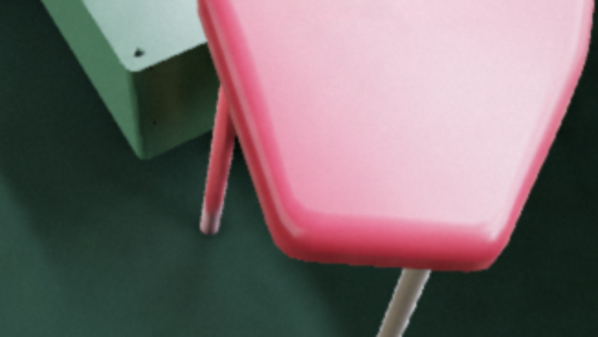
Give the depth of the pink stool at (430, 26) relative to the camera. Report lengths in cm. Return JSON.
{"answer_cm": 70.5}

Give the depth of pixel (384, 308) relative to the camera. Report lengths in cm. Return JSON.
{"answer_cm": 110.2}

Give the depth of pixel (2, 118) relative to the camera. Report lengths in cm. Return JSON.
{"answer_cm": 118.4}

Give the depth of pixel (310, 136) relative to the camera. Report lengths in cm. Return JSON.
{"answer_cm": 64.6}

Give the depth of pixel (562, 39) relative to the camera. Report lengths in cm. Return JSON.
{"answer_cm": 70.9}

